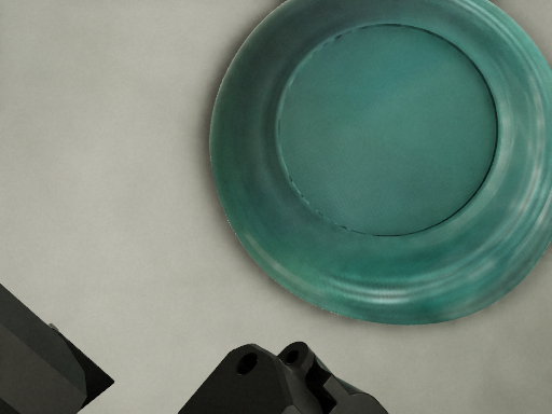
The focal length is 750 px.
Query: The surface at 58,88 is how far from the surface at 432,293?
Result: about 8.8 inches
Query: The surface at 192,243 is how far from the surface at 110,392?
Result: about 3.4 inches
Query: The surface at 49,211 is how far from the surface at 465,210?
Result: about 8.3 inches
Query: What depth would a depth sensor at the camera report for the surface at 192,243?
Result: about 15.1 inches
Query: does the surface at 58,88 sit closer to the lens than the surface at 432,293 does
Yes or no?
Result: no
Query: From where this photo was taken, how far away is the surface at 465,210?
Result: about 13.4 inches
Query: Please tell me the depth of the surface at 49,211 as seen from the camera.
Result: about 15.5 inches
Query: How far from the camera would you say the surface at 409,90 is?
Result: about 13.9 inches
